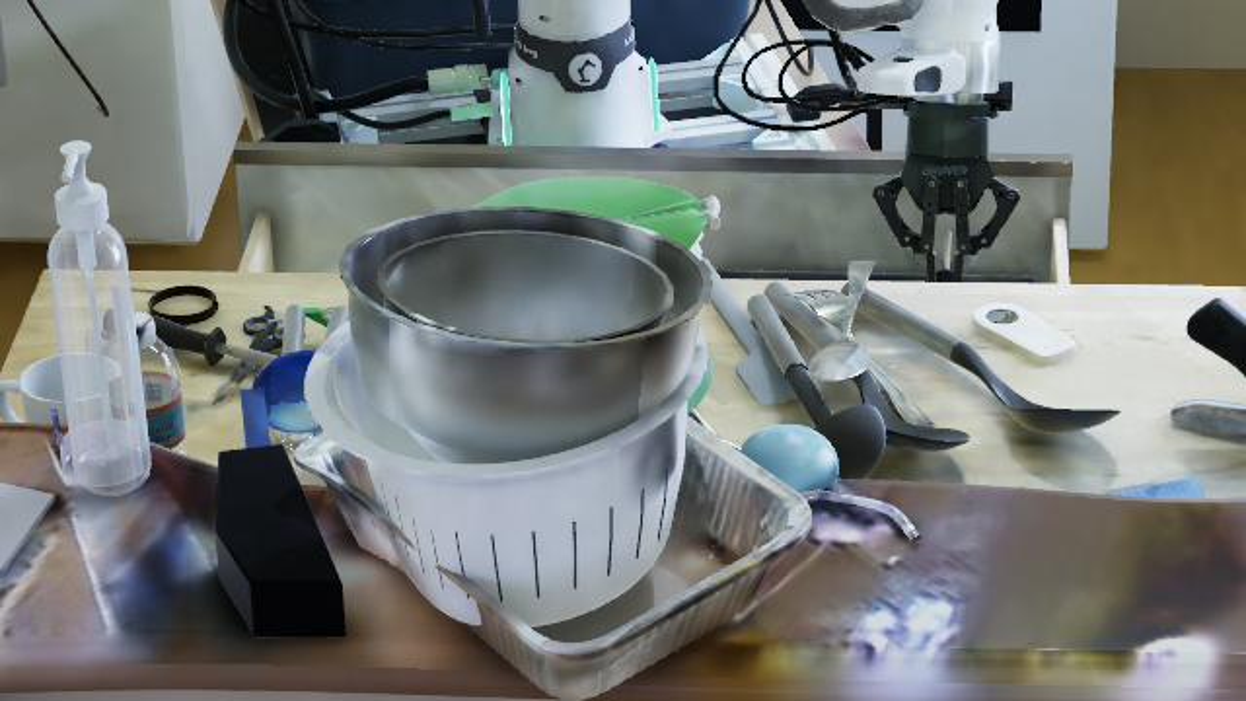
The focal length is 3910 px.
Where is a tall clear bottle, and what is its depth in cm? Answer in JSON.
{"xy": [90, 300], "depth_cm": 275.8}
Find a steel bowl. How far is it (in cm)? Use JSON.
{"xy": [549, 326], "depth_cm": 273.3}
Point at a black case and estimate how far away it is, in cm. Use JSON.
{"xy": [279, 518], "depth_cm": 272.4}
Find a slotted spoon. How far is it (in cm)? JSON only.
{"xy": [937, 441], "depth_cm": 308.5}
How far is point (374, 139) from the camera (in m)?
4.022
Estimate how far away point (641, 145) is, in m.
3.912
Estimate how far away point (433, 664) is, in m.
2.652
